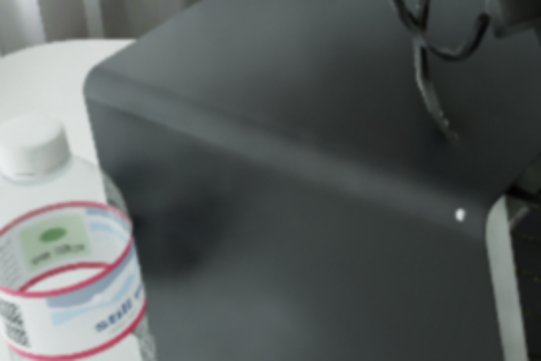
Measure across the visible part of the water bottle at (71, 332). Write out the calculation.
True size: about 6.0 cm
Opposite edges: (7, 349), (147, 314)
Size in pixels = sqrt((147 - 7)^2 + (349 - 314)^2) = 144 px
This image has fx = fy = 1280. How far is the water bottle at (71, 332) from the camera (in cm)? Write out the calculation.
Distance from the camera = focal length * true size / size in pixels = 1280 * 6.0 / 144 = 53.3 cm
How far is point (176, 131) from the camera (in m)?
0.52
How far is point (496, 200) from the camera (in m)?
0.46
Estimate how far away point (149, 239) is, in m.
0.57
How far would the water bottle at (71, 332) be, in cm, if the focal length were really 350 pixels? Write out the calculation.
Distance from the camera = focal length * true size / size in pixels = 350 * 6.0 / 144 = 14.6 cm
